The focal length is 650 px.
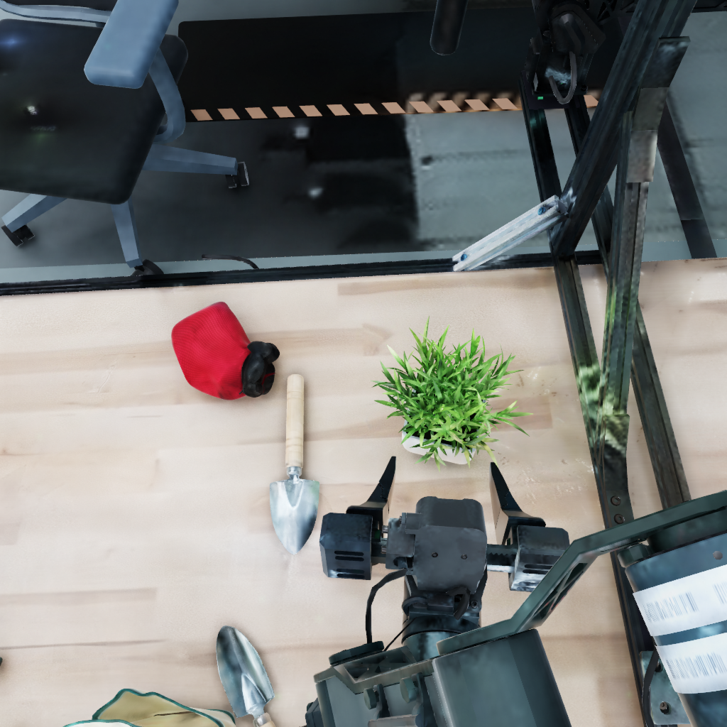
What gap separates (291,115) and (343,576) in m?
1.767

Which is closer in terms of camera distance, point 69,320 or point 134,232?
point 69,320

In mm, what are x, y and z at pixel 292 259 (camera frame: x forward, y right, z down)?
(1786, -196, -285)

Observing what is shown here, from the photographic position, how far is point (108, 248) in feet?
5.993

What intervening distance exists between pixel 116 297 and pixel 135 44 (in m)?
0.733

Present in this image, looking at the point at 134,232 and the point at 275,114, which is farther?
the point at 275,114

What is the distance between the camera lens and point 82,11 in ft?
5.114

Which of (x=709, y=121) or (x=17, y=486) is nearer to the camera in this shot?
(x=17, y=486)

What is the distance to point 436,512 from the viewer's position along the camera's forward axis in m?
0.436

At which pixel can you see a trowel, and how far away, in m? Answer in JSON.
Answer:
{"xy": [299, 506], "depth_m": 0.603}

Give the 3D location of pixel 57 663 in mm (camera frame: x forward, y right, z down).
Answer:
(562, -265, 259)

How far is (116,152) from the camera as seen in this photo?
141.1 cm

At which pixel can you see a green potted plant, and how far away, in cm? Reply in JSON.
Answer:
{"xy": [444, 405], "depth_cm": 51.3}

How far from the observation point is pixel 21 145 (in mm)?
1432

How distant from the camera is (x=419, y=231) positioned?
1809 mm

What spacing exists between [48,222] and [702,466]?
1.828 m

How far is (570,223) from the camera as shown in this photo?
64.2 cm

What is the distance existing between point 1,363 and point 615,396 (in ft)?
2.027

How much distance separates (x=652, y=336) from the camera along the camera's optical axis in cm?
67.4
